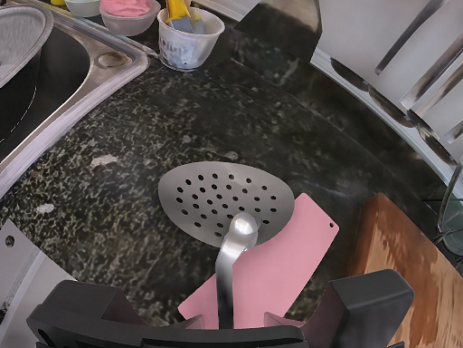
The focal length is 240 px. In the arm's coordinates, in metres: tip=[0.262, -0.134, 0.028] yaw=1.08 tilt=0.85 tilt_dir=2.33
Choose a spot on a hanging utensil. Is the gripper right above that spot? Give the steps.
Hanging utensil: at (456, 53)
Going straight down, the gripper lands at: (222, 315)
Gap right in the picture ≈ 0.166 m
Gap up in the picture ≈ 0.167 m
Picture right, in the arm's axes = (cos(yaw), sin(yaw)) = (cos(1.08), sin(1.08)) = (0.471, 0.882)
Picture up, in the arm's axes = (-sin(yaw), cos(yaw)) = (-0.882, 0.471)
Move = gap right × picture right + gap up × picture up = 0.166 × (0.471, 0.882) + 0.167 × (-0.882, 0.471) = (-0.069, 0.225) m
Target = tip + move = (0.262, -0.134) + (-0.069, 0.225) = (0.193, 0.091) m
Length of the move = √((-0.069)² + 0.225²) = 0.235 m
Lined up (within 0.02 m)? 0.235 ≥ 0.02, so no
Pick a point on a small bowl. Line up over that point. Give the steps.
Small bowl: at (145, 22)
Going straight down, the gripper lands at: (222, 315)
Gap right in the picture ≈ -0.114 m
Gap up in the picture ≈ 0.335 m
Picture right, in the arm's axes = (cos(yaw), sin(yaw)) = (cos(1.08), sin(1.08)) = (0.471, 0.882)
Picture up, in the arm's axes = (-sin(yaw), cos(yaw)) = (-0.882, 0.471)
Move = gap right × picture right + gap up × picture up = -0.114 × (0.471, 0.882) + 0.335 × (-0.882, 0.471) = (-0.349, 0.057) m
Target = tip + move = (0.262, -0.134) + (-0.349, 0.057) = (-0.087, -0.077) m
Length of the move = √((-0.349)² + 0.057²) = 0.354 m
Already lined up (within 0.02 m)? 0.354 ≥ 0.02, so no
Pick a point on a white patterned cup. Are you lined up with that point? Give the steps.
White patterned cup: at (174, 49)
Going straight down, the gripper lands at: (222, 315)
Gap right in the picture ≈ -0.063 m
Gap up in the picture ≈ 0.269 m
Picture right, in the arm's axes = (cos(yaw), sin(yaw)) = (cos(1.08), sin(1.08)) = (0.471, 0.882)
Picture up, in the arm's axes = (-sin(yaw), cos(yaw)) = (-0.882, 0.471)
Move = gap right × picture right + gap up × picture up = -0.063 × (0.471, 0.882) + 0.269 × (-0.882, 0.471) = (-0.267, 0.071) m
Target = tip + move = (0.262, -0.134) + (-0.267, 0.071) = (-0.005, -0.063) m
Length of the move = √((-0.267)² + 0.071²) = 0.276 m
Lined up (within 0.02 m)? 0.276 ≥ 0.02, so no
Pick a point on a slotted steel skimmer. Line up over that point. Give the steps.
Slotted steel skimmer: at (245, 225)
Going straight down, the gripper lands at: (222, 315)
Gap right in the picture ≈ 0.008 m
Gap up in the picture ≈ 0.064 m
Picture right, in the arm's axes = (cos(yaw), sin(yaw)) = (cos(1.08), sin(1.08)) = (0.471, 0.882)
Picture up, in the arm's axes = (-sin(yaw), cos(yaw)) = (-0.882, 0.471)
Move = gap right × picture right + gap up × picture up = 0.008 × (0.471, 0.882) + 0.064 × (-0.882, 0.471) = (-0.053, 0.037) m
Target = tip + move = (0.262, -0.134) + (-0.053, 0.037) = (0.209, -0.097) m
Length of the move = √((-0.053)² + 0.037²) = 0.065 m
Already lined up (within 0.02 m)? 0.065 ≥ 0.02, so no
